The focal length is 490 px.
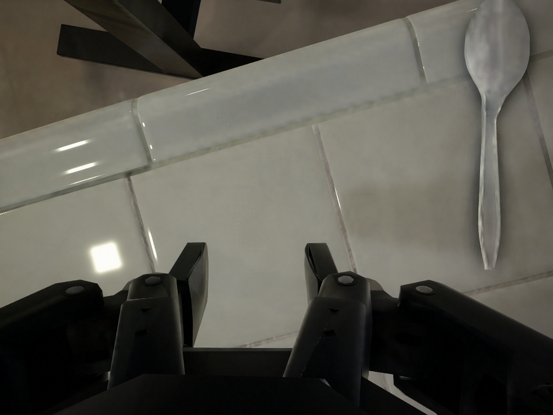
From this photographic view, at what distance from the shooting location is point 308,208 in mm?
268

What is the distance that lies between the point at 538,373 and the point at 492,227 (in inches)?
6.87

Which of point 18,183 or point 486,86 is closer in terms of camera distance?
point 486,86

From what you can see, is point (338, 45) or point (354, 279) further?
point (338, 45)

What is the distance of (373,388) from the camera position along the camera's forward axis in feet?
0.279

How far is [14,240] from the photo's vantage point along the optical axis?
28.7 cm

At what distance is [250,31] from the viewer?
3.872 feet

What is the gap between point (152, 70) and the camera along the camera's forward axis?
3.691 ft

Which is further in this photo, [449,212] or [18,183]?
[18,183]

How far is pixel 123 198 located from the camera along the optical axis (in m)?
0.279

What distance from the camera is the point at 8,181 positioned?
0.934ft

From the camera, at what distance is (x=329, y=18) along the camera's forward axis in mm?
1160

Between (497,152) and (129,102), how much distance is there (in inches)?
7.97

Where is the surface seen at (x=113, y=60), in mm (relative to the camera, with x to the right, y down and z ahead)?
(-380, -341, 1134)

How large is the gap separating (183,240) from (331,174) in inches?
3.59

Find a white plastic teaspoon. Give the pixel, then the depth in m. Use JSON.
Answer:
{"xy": [504, 65], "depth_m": 0.243}

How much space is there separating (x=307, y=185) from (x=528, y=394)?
0.197 m

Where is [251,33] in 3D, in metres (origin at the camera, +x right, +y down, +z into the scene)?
(-0.060, -0.422, 1.180)
